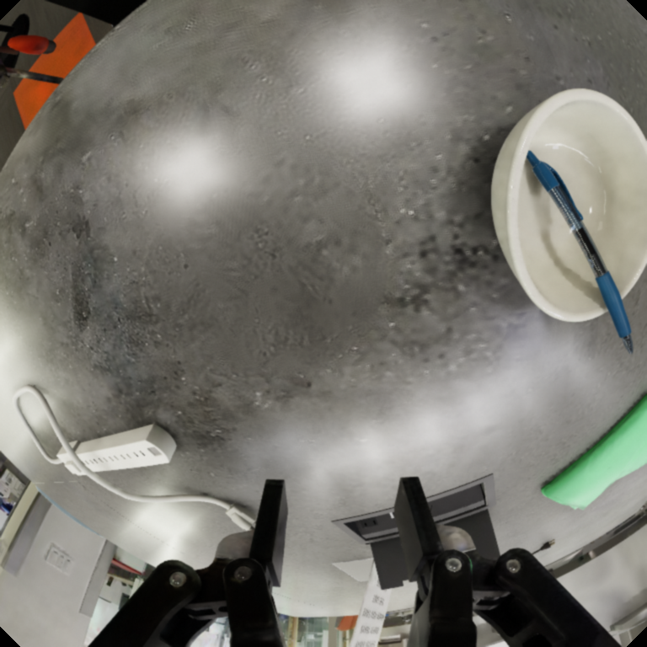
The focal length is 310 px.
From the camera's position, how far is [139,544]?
0.545 m

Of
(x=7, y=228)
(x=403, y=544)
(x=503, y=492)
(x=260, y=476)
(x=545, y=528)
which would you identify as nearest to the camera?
(x=403, y=544)

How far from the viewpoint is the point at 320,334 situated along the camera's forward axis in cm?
21.7

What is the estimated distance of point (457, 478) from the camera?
1.023ft

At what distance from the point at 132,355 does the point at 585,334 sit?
1.362 feet

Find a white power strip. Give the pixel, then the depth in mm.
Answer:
(163, 447), 264 mm

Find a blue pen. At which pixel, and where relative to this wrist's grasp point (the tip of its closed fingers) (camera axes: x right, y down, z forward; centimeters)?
(574,216), offset (14.0, -13.1, 1.8)

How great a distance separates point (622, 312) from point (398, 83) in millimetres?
189

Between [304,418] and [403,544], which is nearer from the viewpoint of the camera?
[403,544]

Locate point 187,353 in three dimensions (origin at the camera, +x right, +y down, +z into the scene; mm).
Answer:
(-110, 24, 229)

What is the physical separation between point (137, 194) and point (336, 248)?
14.1cm

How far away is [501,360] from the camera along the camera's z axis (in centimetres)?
22.6

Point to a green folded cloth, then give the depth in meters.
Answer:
[577, 490], 0.319 meters

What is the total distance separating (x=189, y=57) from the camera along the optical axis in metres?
0.124

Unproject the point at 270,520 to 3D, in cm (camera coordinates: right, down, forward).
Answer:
(-1.7, 6.4, 8.5)

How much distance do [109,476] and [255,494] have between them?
25.5cm

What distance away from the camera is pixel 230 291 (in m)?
0.202

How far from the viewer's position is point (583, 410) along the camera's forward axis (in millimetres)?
262

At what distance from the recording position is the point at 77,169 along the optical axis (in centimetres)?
15.4

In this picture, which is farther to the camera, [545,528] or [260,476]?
[545,528]
